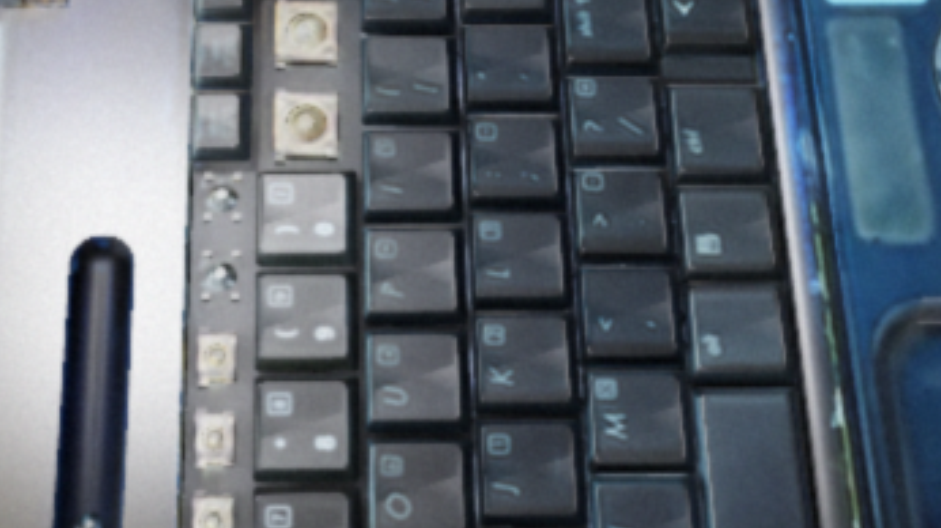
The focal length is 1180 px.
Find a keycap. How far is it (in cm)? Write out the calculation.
Location: (300, 235)
Edges: (255, 217), (356, 217)
Size in the image = 356 - 255 = 101 px
True size ~ 1.8 cm
Depth = focal length * true size / size in the image = 1180 * 1.8 / 101 = 21.0 cm
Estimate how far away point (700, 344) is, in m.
0.20
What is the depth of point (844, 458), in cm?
19.7
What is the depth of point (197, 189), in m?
0.21
